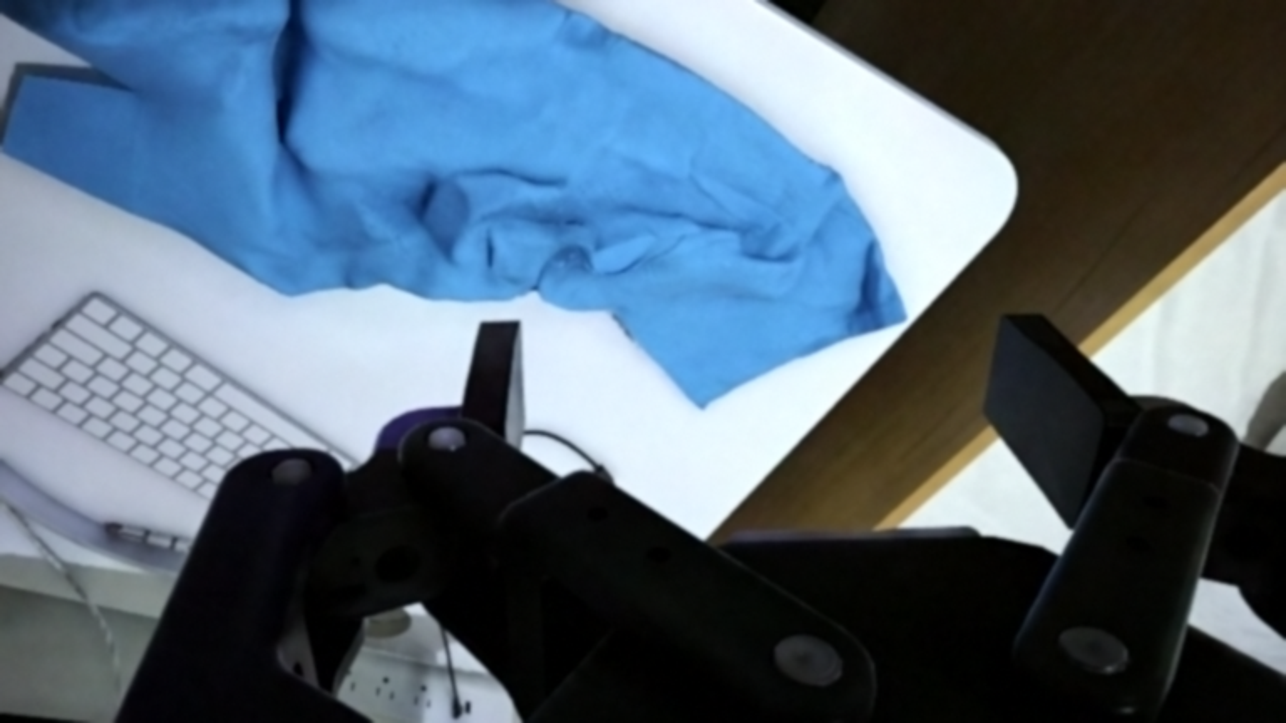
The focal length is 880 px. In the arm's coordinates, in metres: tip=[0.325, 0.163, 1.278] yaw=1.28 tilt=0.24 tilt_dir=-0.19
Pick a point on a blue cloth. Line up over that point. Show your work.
Blue cloth: pixel (672, 206)
Spot straight below the gripper: above the picture
Error right in the picture ≈ 0.027 m
Error up in the picture ≈ -0.175 m
Picture right, in the arm's axes = (cos(yaw), sin(yaw)) = (cos(1.28), sin(1.28)) = (0.287, 0.958)
Picture up, in the arm's axes = (-sin(yaw), cos(yaw)) = (-0.958, 0.287)
Move = error right × picture right + error up × picture up = 0.027 × (0.287, 0.958) + (-0.175) × (-0.958, 0.287) = (0.175, -0.024) m
New position = tip + move = (0.325, 0.163) + (0.175, -0.024) = (0.500, 0.139) m
Distance to move = √(0.175² + (-0.024)²) = 0.177 m
Lined up before moving (within 0.02 m)? 0.177 ≥ 0.02, so no
